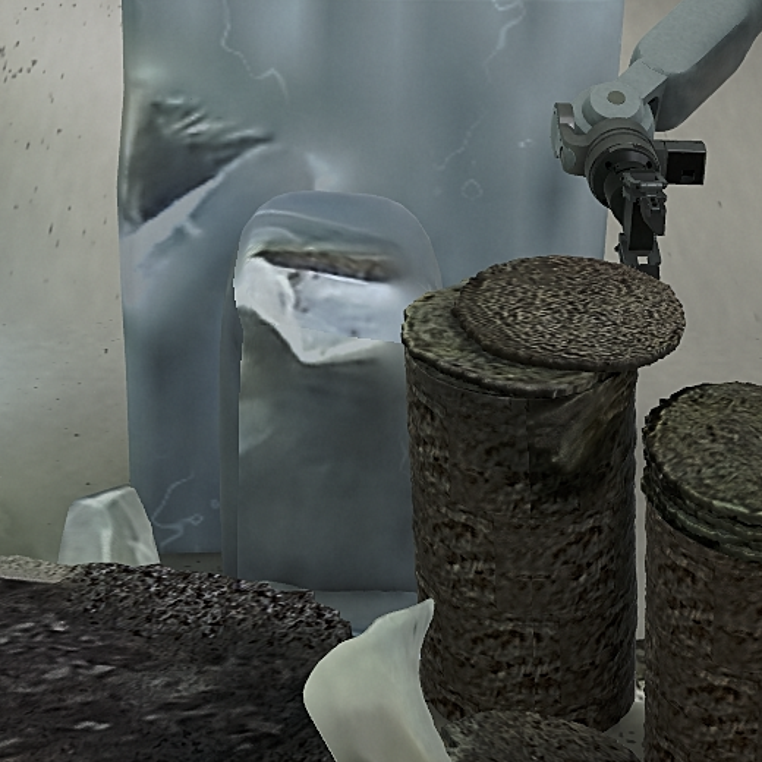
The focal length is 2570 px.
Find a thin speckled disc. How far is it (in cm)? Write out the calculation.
Position in the image: (528, 308)
Edges: (454, 305), (685, 321)
Apparent size = sqrt((685 - 454)**2 + (321 - 305)**2) = 232 px
True size ~ 20.9 cm
Distance = focal length * true size / apparent size = 2570 * 20.9 / 232 = 231.5 cm
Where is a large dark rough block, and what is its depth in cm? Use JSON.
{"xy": [54, 730], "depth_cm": 221.1}
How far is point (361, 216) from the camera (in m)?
3.323
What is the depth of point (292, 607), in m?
2.390
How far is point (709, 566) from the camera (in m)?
2.125
